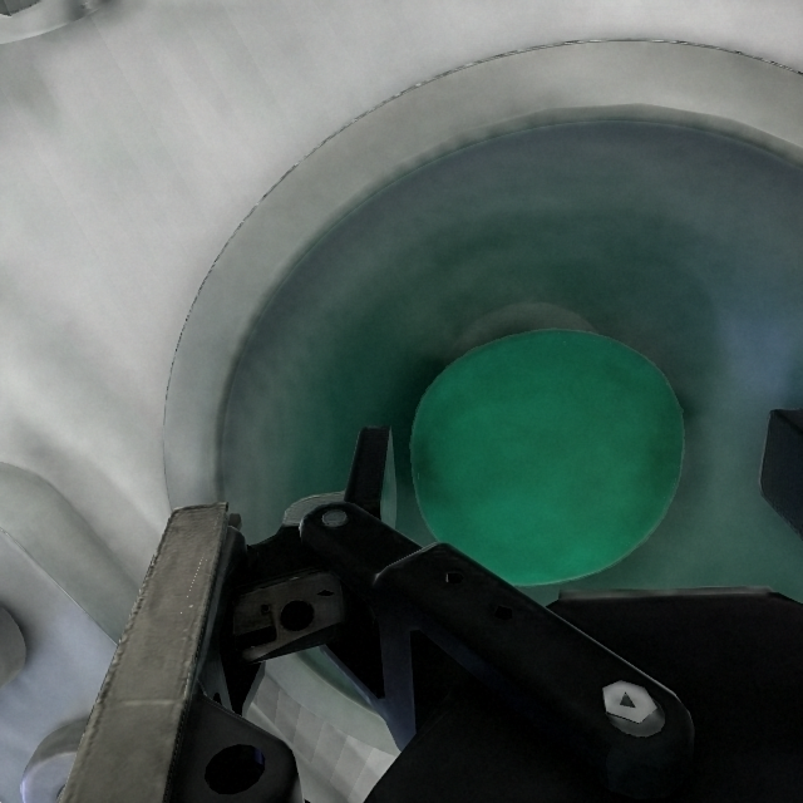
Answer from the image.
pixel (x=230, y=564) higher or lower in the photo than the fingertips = lower
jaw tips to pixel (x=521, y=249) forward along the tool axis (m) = 0.020
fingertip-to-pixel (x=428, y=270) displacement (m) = left: 0.034, then up: 0.037, then forward: 0.016
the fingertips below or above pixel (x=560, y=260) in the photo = below
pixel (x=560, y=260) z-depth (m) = 0.173
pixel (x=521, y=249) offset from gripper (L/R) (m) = left: 0.011
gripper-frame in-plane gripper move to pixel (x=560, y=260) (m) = left: 0.000, then up: 0.039
